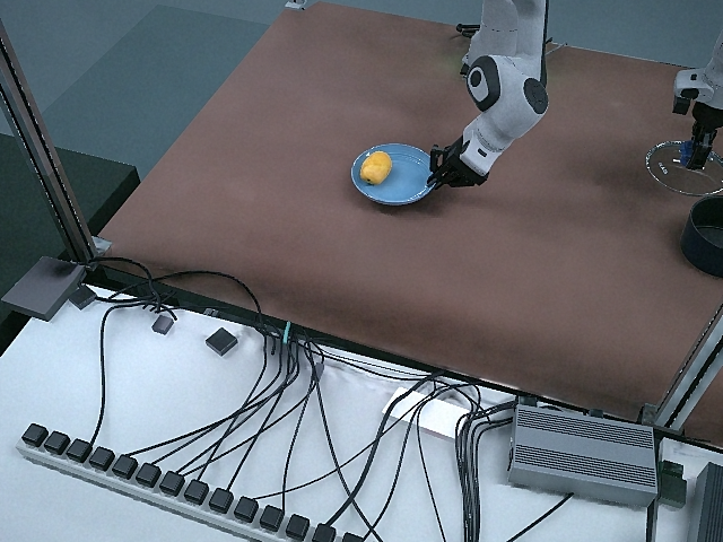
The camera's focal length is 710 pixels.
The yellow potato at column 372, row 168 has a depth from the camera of 5 ft.
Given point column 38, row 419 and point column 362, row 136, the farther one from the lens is point column 362, row 136.
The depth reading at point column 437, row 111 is 6 ft.
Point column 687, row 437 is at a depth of 4 ft.
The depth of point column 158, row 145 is 10 ft.
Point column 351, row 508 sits 4 ft from the camera.
